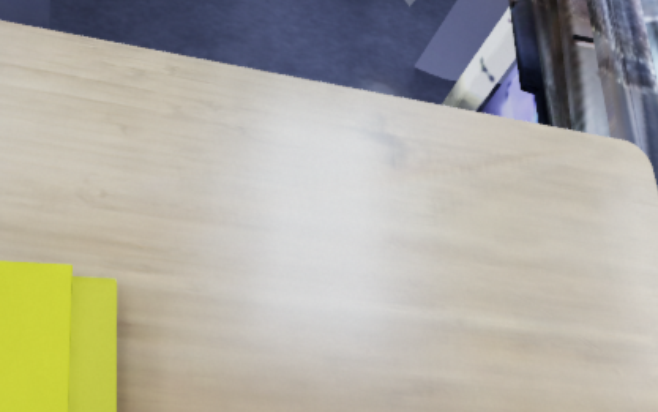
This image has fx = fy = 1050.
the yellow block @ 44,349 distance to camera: 47.0 cm.
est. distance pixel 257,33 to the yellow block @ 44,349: 128.5 cm.
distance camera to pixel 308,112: 62.9 cm.
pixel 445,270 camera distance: 60.2 cm.
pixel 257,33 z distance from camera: 170.8 cm.
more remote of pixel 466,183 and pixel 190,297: Pixel 466,183.
